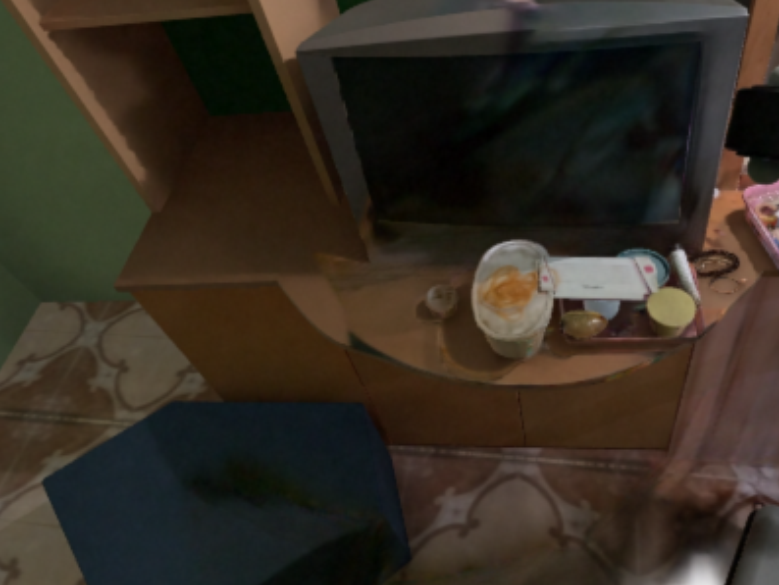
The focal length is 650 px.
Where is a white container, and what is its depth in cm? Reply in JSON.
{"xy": [519, 299], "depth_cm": 101.5}
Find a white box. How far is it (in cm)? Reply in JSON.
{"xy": [603, 269], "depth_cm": 103.9}
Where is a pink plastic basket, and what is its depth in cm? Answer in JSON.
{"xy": [766, 193], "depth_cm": 114.9}
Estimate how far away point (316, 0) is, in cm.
123.8
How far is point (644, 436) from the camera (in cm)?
162.7
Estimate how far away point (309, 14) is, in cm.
119.7
